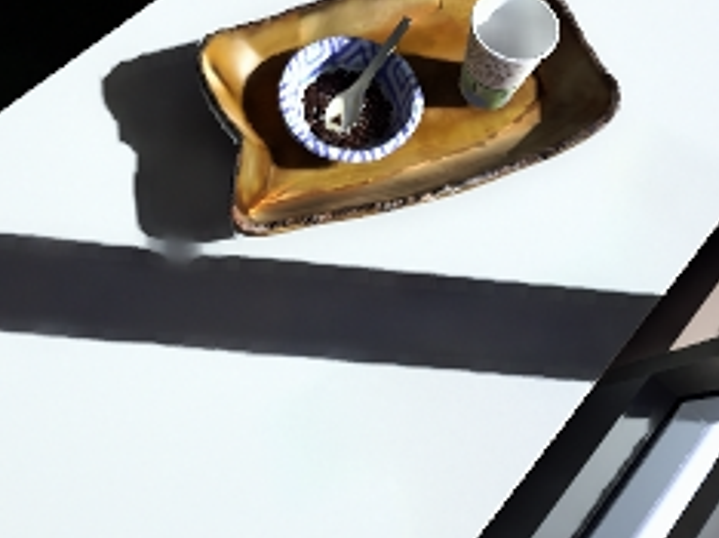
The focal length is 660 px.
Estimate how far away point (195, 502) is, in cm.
58.7
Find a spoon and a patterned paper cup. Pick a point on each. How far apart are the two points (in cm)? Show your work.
Spoon: at (351, 115), depth ≈ 71.3 cm
Patterned paper cup: at (493, 35), depth ≈ 71.3 cm
Difference across the image ≈ 17.7 cm
Depth difference = 71.3 − 71.3 = 0.0 cm
Straight-line distance = √(difference across the image² + depth difference²) = √(17.7² + 0.0²) = 17.7 cm
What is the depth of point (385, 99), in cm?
72.8
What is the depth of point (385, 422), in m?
0.625
